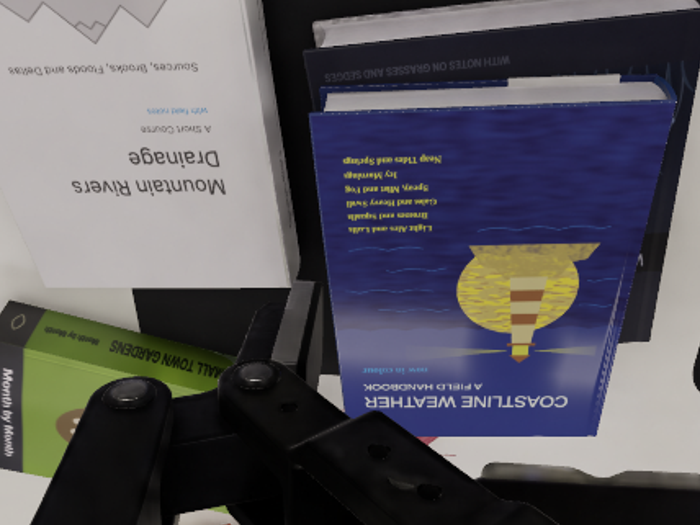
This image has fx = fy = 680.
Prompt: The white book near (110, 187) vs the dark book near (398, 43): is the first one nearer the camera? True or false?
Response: False.

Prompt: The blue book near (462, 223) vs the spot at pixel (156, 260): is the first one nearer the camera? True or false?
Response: True.

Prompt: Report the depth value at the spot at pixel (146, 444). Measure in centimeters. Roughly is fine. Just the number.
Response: 9

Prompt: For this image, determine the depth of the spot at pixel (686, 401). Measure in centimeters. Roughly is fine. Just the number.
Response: 59

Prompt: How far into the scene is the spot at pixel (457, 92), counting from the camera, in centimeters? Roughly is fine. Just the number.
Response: 36

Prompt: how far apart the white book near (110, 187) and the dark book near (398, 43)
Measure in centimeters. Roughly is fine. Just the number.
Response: 21

